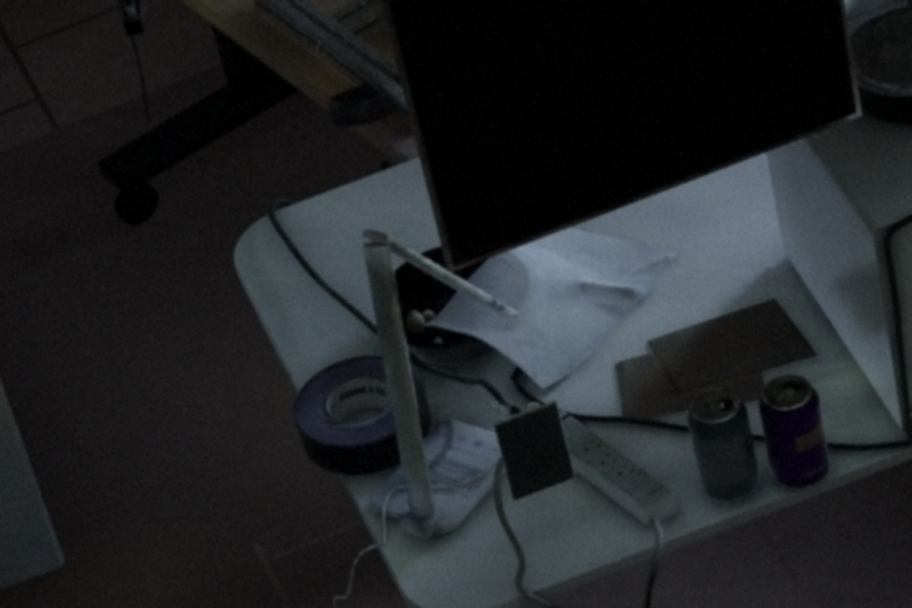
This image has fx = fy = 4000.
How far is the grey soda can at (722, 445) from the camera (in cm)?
449.1
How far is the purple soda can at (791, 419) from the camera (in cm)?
449.1
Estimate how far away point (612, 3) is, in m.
3.93
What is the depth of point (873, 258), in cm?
426.5
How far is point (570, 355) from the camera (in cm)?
465.1
